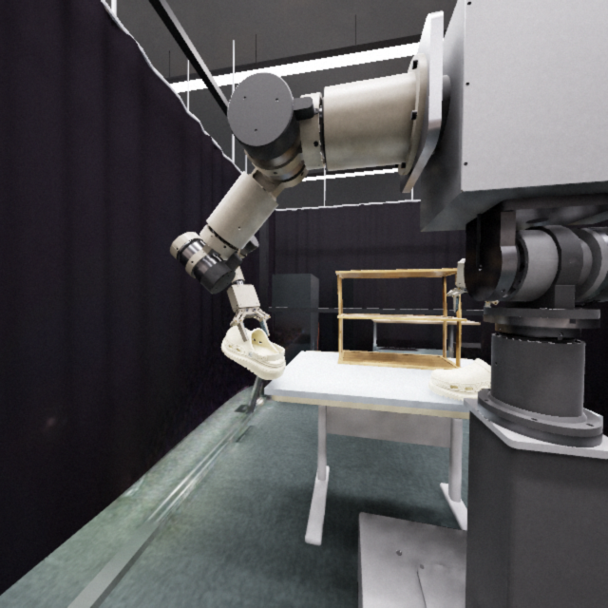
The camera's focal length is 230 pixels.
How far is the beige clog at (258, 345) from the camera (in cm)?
70.2
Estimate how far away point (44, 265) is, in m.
0.768
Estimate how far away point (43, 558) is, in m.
0.775
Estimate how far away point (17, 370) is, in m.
0.716
